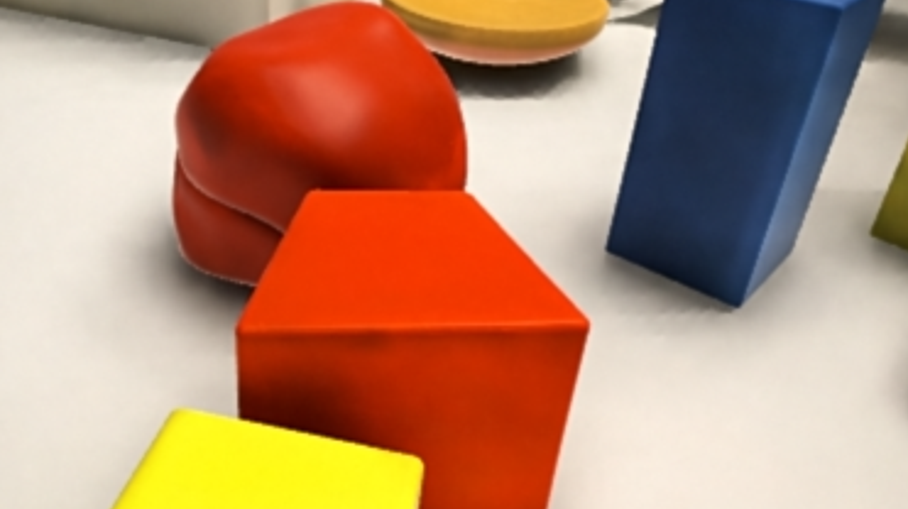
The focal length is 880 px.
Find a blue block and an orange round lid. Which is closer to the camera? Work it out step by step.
Blue block: pixel (708, 104), depth: about 16.0 cm
Orange round lid: pixel (542, 3), depth: about 26.9 cm
Comparison: 16.0 < 26.9
Closer to the camera: blue block
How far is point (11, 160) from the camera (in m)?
0.215
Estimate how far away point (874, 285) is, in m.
0.181
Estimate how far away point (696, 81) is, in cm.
16.0
